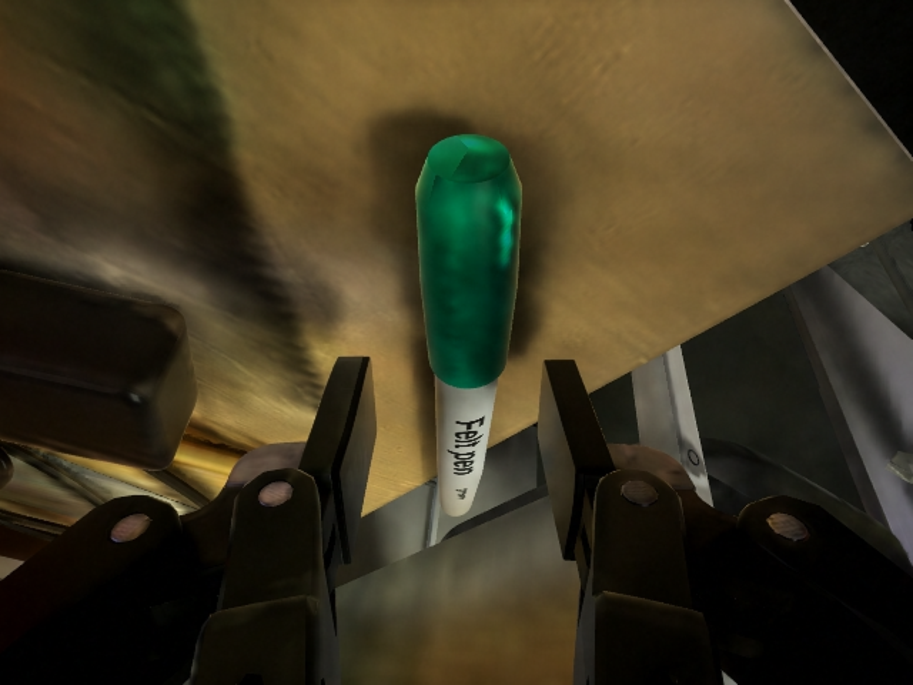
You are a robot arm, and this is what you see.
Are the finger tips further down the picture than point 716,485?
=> No.
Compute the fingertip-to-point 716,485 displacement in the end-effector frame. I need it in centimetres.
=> Approximately 10.9 centimetres right, 9.1 centimetres down and 6.8 centimetres forward.
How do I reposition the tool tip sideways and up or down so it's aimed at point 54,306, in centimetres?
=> You'd go 9.1 centimetres left and 1.8 centimetres up.
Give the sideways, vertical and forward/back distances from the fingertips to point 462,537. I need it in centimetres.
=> Approximately 0.4 centimetres right, 17.2 centimetres down and 11.4 centimetres forward.
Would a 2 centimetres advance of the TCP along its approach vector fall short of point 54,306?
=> no
